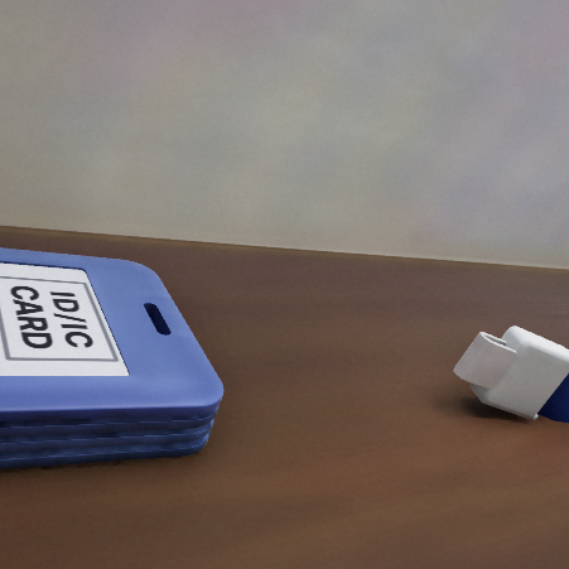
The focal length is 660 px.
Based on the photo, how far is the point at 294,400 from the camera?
184 mm

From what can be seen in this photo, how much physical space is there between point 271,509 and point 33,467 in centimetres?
5.0

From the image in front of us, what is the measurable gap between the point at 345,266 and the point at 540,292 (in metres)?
0.12

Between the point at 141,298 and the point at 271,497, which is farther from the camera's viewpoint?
the point at 141,298

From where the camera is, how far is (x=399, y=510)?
156 millimetres

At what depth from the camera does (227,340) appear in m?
0.20

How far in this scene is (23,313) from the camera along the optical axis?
152 mm

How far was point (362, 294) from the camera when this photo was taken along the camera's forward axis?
0.880 feet

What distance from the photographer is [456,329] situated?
0.870 feet

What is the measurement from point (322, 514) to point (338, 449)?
0.03m

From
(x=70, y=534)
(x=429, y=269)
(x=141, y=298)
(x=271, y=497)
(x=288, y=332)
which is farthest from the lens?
(x=429, y=269)

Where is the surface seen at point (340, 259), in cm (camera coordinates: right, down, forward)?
(2.5, -1.1, 29.7)

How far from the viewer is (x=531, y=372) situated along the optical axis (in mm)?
204

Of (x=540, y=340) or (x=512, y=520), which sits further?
(x=540, y=340)

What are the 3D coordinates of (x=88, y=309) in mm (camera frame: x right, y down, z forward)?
(-48, 6, 163)

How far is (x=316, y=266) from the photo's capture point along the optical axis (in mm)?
280

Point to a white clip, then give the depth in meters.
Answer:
(517,367), 0.201 meters

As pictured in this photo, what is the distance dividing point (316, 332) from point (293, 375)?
3.2cm
